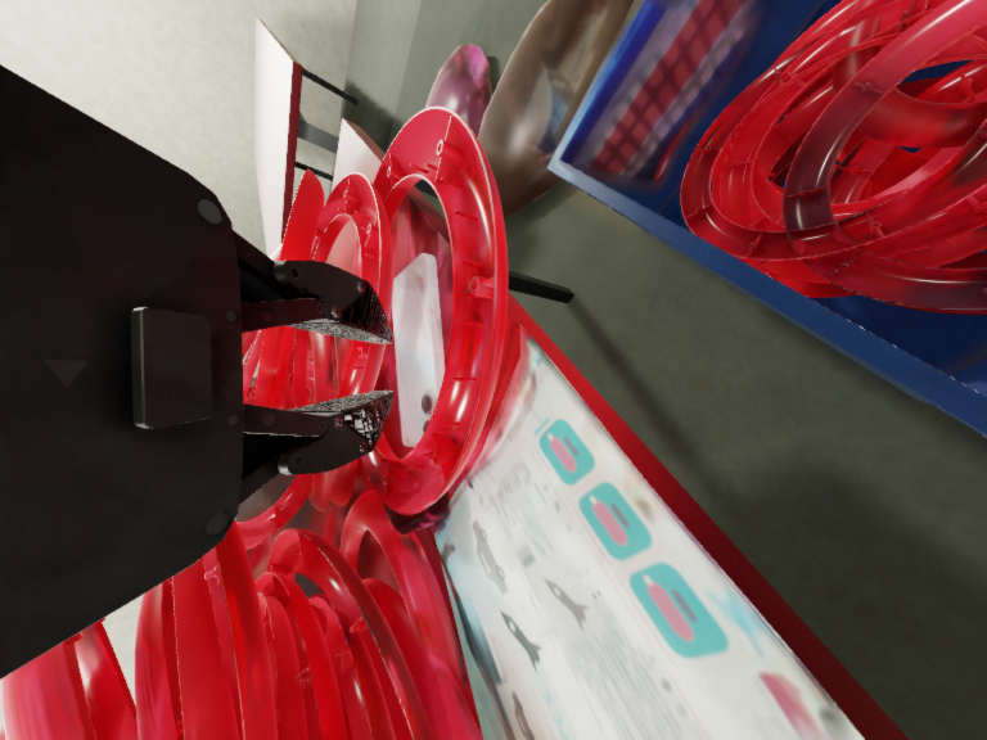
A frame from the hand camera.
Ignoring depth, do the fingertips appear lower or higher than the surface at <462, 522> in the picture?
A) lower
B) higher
B) higher
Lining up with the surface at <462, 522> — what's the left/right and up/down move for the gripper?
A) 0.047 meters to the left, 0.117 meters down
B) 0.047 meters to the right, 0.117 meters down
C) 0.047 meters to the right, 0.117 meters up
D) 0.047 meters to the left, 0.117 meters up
B) 0.047 meters to the right, 0.117 meters down
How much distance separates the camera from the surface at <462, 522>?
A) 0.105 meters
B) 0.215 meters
B) 0.215 meters
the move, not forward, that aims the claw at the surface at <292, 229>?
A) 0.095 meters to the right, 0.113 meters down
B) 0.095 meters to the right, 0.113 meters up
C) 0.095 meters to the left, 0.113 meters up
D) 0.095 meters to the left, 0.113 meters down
C) 0.095 meters to the left, 0.113 meters up
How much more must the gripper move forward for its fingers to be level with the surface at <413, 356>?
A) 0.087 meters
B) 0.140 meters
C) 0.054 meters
C) 0.054 meters
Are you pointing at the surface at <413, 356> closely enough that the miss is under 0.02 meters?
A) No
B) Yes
B) Yes
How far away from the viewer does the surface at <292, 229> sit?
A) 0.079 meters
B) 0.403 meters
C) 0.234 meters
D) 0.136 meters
C) 0.234 meters
